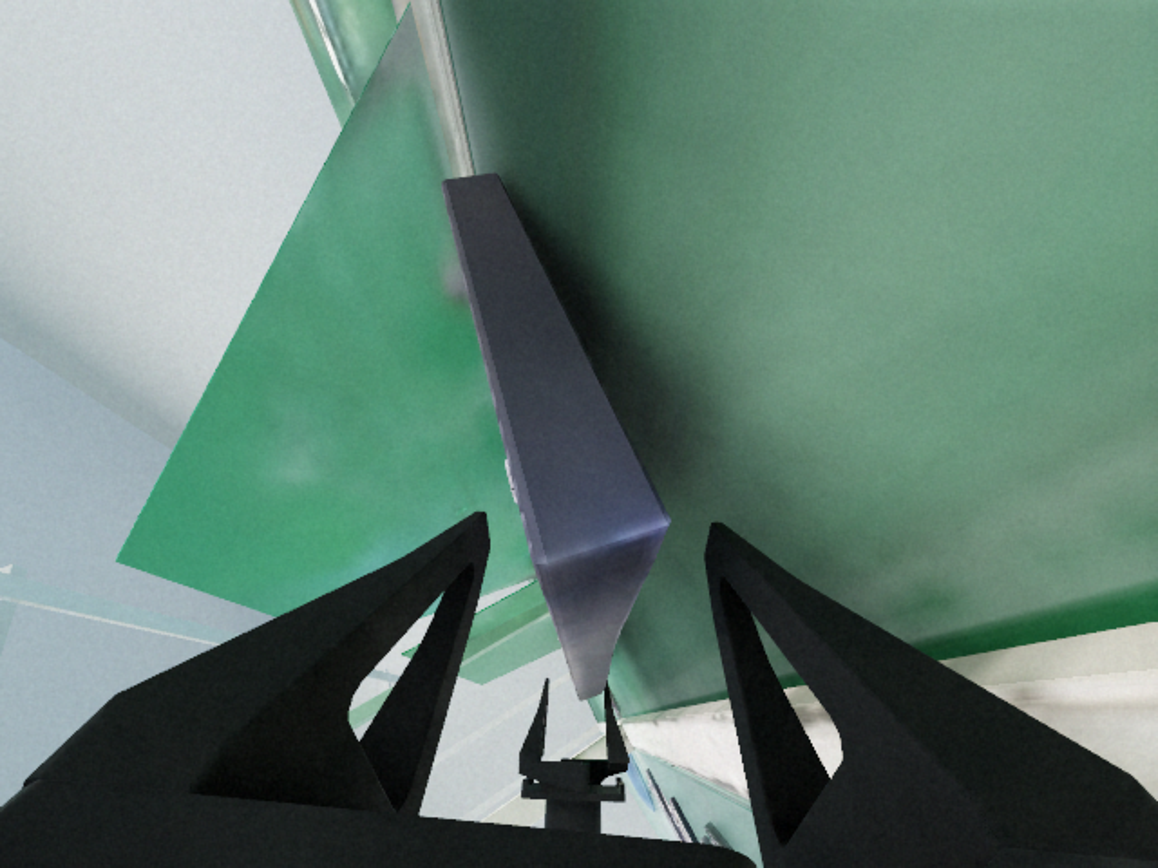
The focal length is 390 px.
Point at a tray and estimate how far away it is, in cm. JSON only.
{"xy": [585, 532], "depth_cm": 8.1}
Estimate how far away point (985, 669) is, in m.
0.071
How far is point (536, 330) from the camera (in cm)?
12.3
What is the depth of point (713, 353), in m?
0.114
